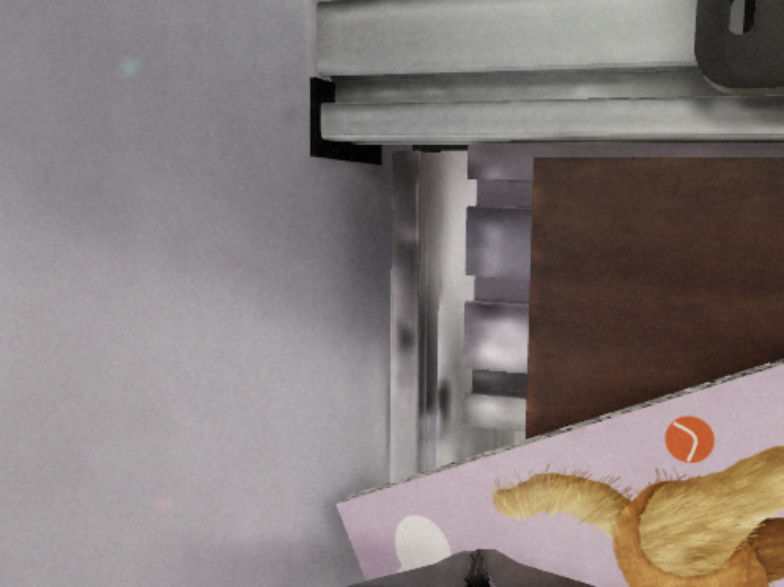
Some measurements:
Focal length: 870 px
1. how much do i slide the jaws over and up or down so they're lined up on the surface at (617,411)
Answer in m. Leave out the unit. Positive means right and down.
[0.039, -0.031]
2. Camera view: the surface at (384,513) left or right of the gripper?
left
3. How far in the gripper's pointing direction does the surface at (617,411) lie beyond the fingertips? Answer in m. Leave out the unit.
0.040
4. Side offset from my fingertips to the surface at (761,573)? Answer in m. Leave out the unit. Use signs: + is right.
0.076
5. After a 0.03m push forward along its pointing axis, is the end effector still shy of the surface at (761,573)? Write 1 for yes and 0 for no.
0
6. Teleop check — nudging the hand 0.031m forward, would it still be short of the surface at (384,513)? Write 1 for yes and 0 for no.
1
